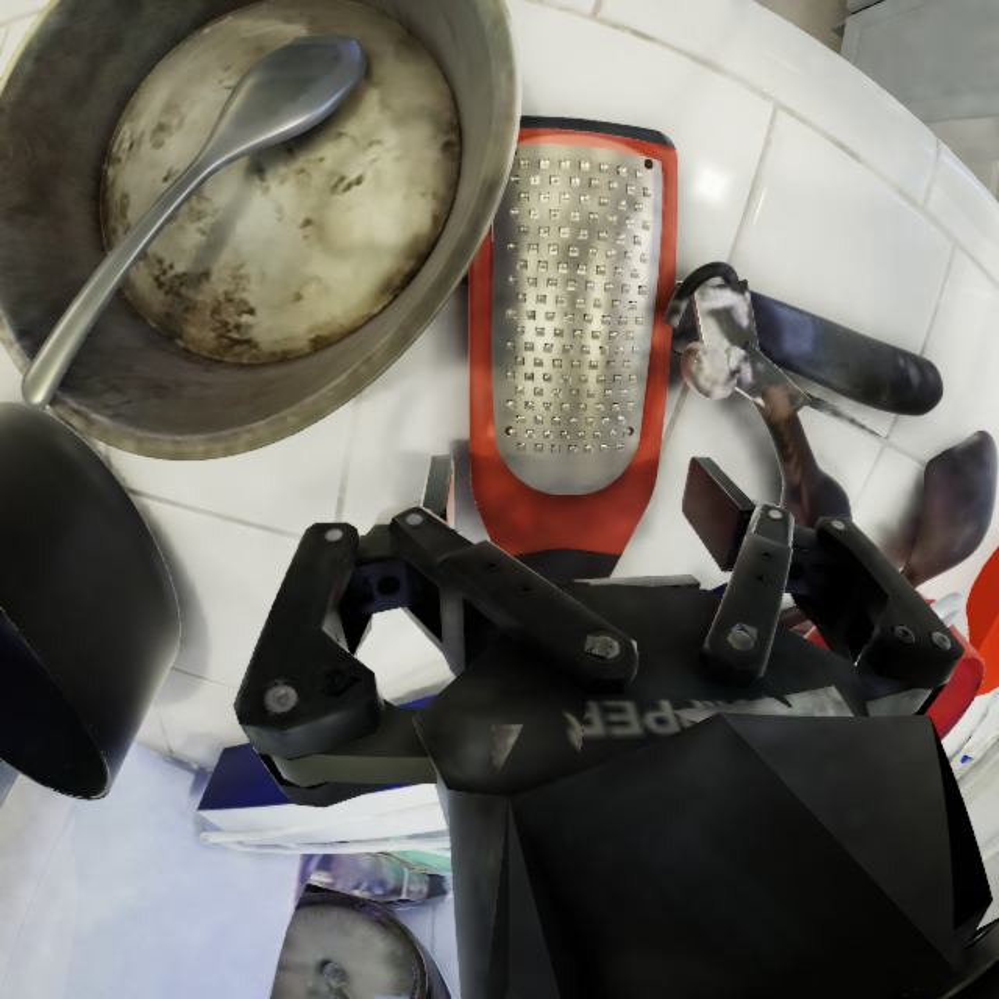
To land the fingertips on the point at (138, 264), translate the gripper 15.6 cm to the left, 8.3 cm up and 1.1 cm forward.
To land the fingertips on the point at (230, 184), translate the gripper 11.4 cm to the left, 10.4 cm up and 1.1 cm forward.
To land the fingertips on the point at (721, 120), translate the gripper 5.2 cm to the right, 12.6 cm up and 1.4 cm forward.
